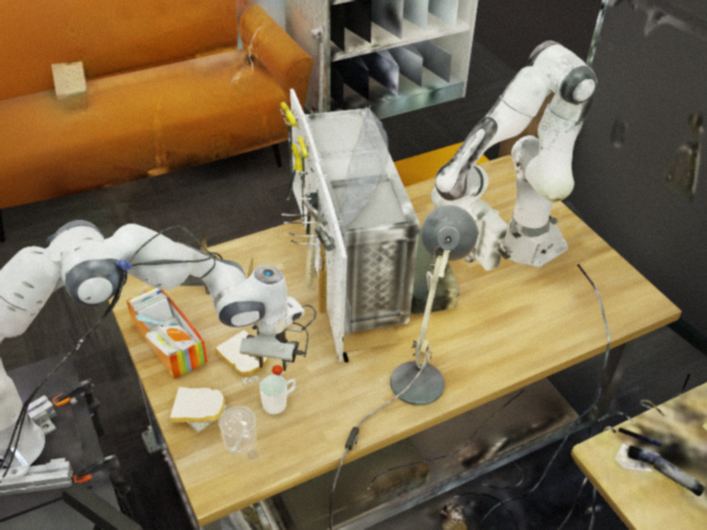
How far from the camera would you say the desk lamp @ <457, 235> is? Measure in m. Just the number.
1.91

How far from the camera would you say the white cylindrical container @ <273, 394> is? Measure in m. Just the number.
2.17

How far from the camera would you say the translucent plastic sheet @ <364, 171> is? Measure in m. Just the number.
2.24

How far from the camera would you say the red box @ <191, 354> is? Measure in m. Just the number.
2.20

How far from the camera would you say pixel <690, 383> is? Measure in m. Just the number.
3.19

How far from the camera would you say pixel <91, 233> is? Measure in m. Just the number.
1.69

